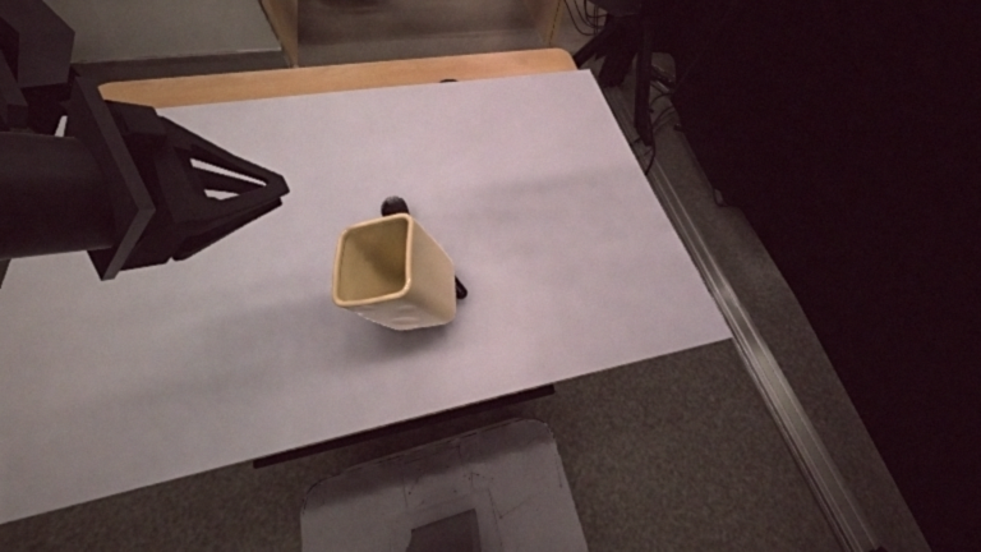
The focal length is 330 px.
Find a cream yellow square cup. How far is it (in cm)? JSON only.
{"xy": [413, 272], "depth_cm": 27.2}
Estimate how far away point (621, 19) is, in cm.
122.0
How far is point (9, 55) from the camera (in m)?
0.167
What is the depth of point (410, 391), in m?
0.347
